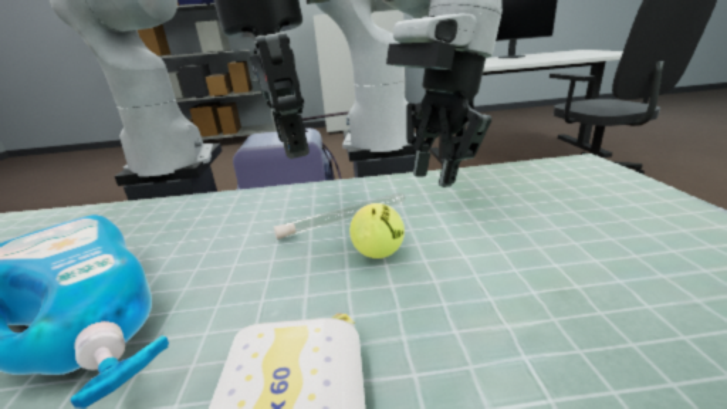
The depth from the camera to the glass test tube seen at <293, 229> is 19.5 inches.
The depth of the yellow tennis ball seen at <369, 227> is 15.8 inches.
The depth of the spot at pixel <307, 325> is 10.9 inches.
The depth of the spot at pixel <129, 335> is 12.6 inches.
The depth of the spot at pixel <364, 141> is 31.2 inches.
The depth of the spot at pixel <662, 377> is 10.5 inches.
